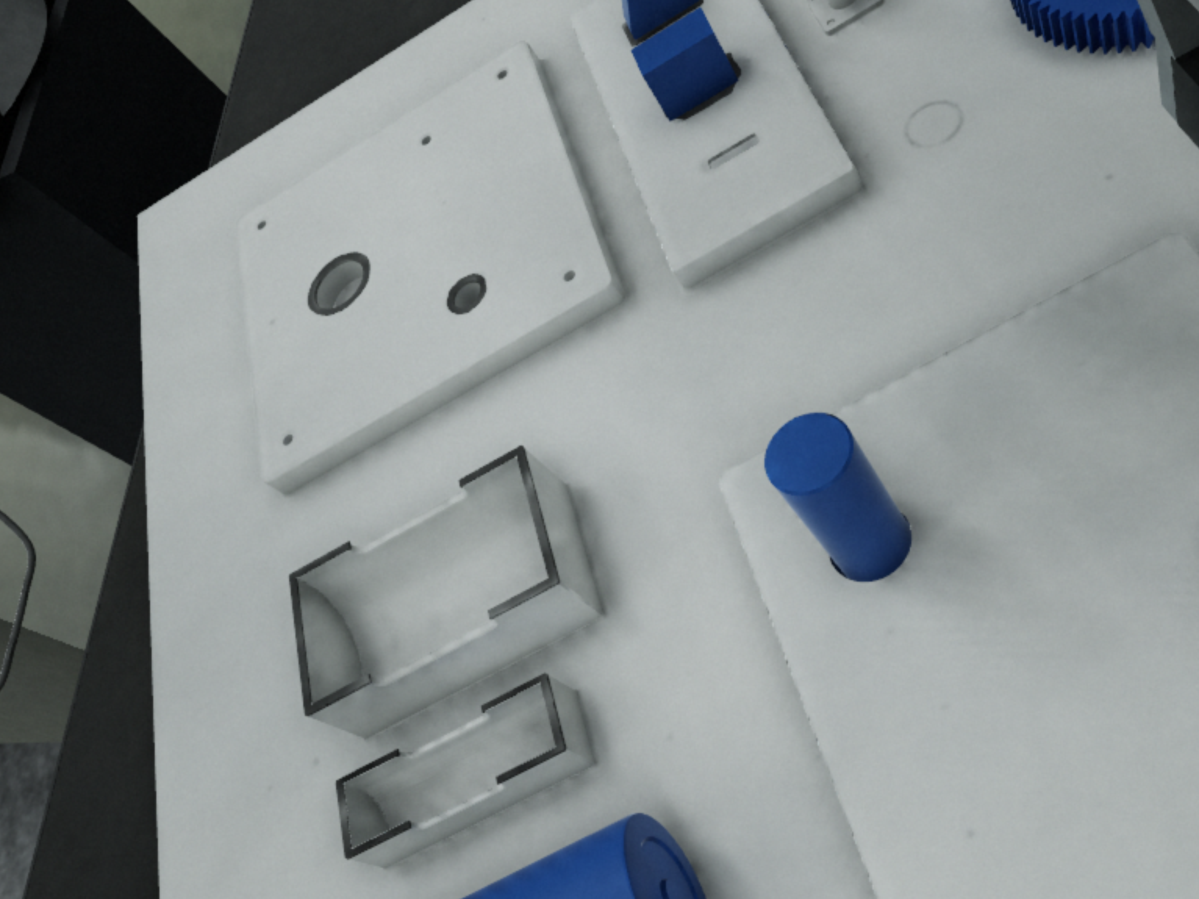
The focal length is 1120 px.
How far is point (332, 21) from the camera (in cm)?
41.7
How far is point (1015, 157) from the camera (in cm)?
26.3
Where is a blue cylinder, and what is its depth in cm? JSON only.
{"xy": [801, 463], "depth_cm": 18.9}
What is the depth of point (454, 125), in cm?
33.6
